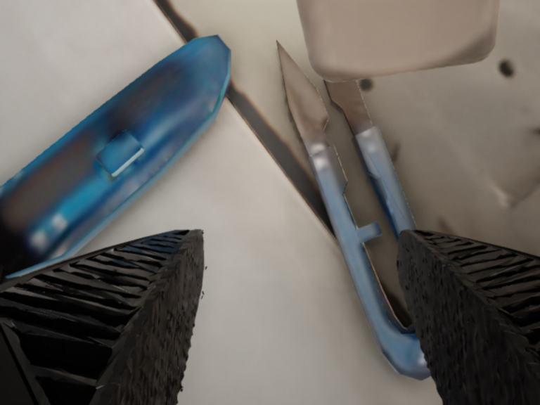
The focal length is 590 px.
Please report the distance between the lens and the blue thread snips @ (372, 296).
=> roughly 16 centimeters
Could you figure out which of point (527, 342) and point (421, 183) is farther away?
=> point (421, 183)
What's the camera's distance to point (254, 127)?
=> roughly 18 centimeters
distance camera point (283, 47)
=> roughly 18 centimeters
Can you measure point (527, 342) to the blue thread snips @ (372, 296)?
=> roughly 9 centimeters
What is the direct line distance between point (50, 190) and point (362, 283)?
=> roughly 9 centimeters
From the camera, how far is point (50, 190)?
=> roughly 16 centimeters
